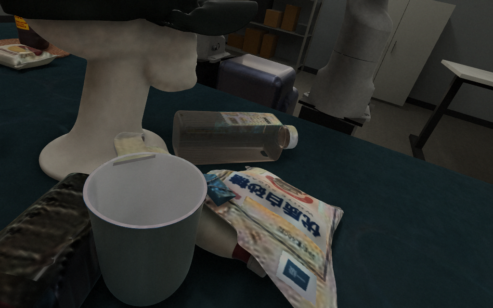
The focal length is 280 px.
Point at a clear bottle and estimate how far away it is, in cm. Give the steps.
Location: (246, 136)
Edge pixels: (172, 137), (289, 140)
Span in pixels = √((289 − 172)² + (140 − 137)²) = 117 px
Actual span ≈ 18.1 cm
Distance from the camera = focal length × actual span ÷ span in pixels = 280 × 18.1 ÷ 117 = 43.3 cm
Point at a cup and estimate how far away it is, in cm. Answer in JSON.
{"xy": [139, 234], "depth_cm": 16.2}
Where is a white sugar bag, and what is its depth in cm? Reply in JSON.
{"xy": [296, 265], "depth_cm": 21.9}
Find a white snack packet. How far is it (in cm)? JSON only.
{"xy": [12, 57], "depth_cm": 53.9}
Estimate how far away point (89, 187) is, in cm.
18.1
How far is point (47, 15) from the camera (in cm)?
24.5
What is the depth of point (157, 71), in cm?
32.9
